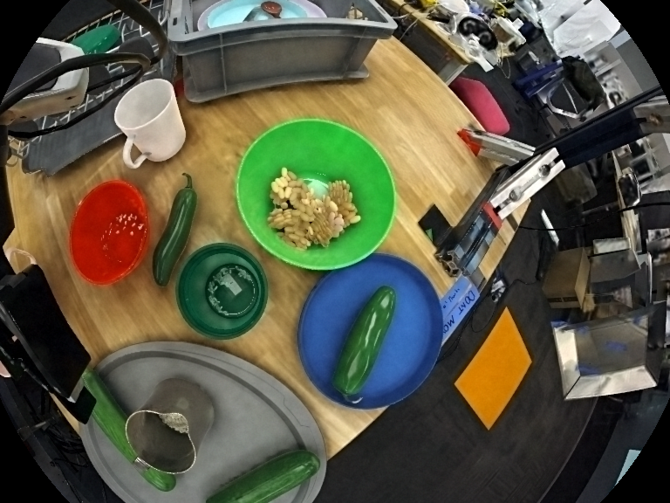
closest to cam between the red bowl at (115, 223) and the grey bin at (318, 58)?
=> red bowl
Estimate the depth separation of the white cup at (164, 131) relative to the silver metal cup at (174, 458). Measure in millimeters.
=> 53
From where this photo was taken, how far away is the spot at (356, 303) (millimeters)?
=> 287
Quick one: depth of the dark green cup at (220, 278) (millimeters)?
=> 249
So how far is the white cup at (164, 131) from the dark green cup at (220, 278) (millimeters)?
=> 173
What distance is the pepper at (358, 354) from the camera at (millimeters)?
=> 240
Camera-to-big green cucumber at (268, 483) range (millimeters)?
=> 186
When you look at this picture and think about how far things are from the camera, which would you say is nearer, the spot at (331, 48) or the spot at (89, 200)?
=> spot at (89, 200)
